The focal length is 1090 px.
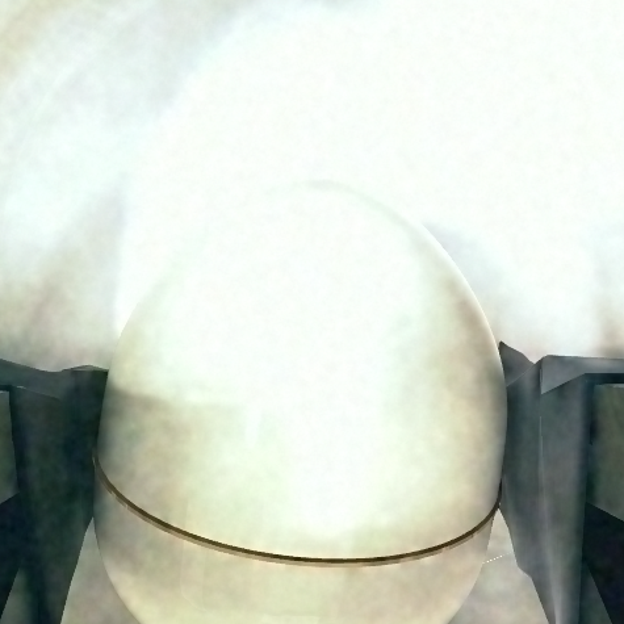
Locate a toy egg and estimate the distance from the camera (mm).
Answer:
(377, 430), 87 mm

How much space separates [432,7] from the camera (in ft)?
0.439

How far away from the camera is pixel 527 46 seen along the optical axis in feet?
0.445

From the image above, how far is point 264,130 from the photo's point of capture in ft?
0.456

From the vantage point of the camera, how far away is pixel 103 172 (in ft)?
0.463

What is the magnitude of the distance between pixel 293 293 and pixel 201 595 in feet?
0.087

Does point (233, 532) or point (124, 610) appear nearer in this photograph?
point (233, 532)

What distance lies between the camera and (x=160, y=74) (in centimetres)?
13.7

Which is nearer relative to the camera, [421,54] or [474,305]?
[474,305]

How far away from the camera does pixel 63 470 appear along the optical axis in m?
0.093

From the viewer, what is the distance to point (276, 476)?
8.7cm

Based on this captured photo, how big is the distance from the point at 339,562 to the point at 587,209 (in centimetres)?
7.2

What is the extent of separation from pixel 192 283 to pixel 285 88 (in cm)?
5.2

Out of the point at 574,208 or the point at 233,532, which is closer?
the point at 233,532

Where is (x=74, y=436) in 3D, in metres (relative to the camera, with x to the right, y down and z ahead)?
(-0.022, 0.011, 0.100)

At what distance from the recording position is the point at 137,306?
100 mm

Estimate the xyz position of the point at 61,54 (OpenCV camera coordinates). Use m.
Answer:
(-0.031, -0.032, 0.134)
